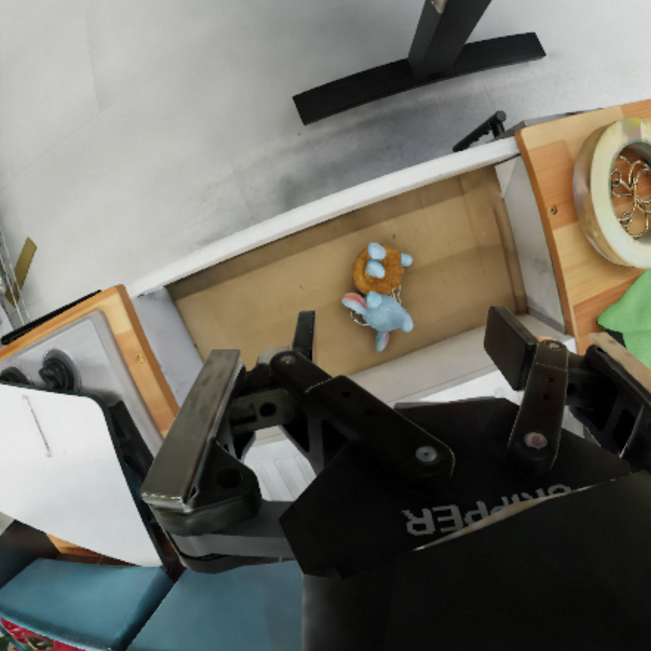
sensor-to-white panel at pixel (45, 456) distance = 271 millimetres.
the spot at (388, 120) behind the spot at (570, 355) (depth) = 610 millimetres.
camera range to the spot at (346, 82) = 675 millimetres.
